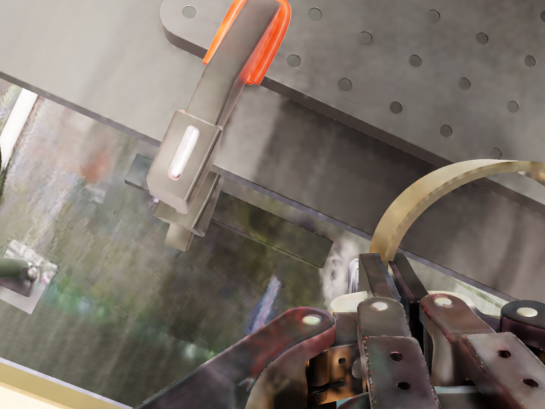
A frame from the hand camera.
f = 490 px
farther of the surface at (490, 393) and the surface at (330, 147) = surface at (330, 147)
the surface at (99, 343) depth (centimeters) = 99.7
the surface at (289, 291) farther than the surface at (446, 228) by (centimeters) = 82.5
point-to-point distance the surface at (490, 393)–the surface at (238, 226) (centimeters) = 88.7
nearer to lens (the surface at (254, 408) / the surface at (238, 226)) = surface at (254, 408)
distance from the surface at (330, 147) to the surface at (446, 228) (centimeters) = 6.8
